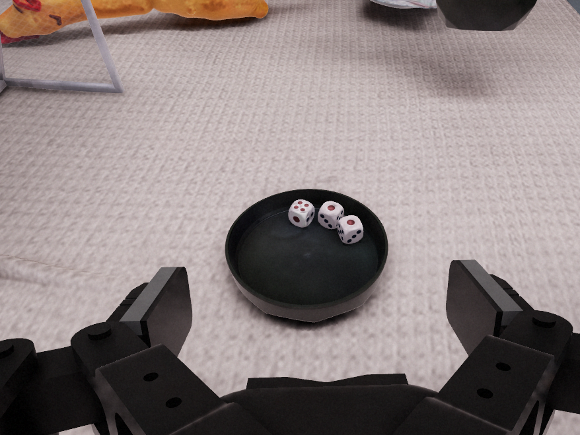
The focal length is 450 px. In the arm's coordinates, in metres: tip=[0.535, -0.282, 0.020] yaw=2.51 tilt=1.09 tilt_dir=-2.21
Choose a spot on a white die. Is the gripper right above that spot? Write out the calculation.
White die: at (302, 212)
Where the gripper would land: (318, 368)
Offset right in the picture ≈ -0.007 m
Offset up in the picture ≈ 0.082 m
Picture right, in the arm's axes = (cos(yaw), sin(yaw)) = (cos(2.51), sin(2.51)) = (-0.807, 0.590)
Picture up, in the arm's axes = (-sin(yaw), cos(yaw)) = (-0.590, -0.807)
Move = offset right * picture right + offset up * picture up = -0.007 * (-0.807, 0.590) + 0.082 * (-0.590, -0.807) = (-0.043, -0.070) m
Target = tip + move = (0.535, -0.282) + (-0.043, -0.070) = (0.492, -0.352) m
Length of the move = sqrt((-0.043)^2 + (-0.070)^2) = 0.082 m
Lined up (within 0.02 m)? 0.082 >= 0.02, so no
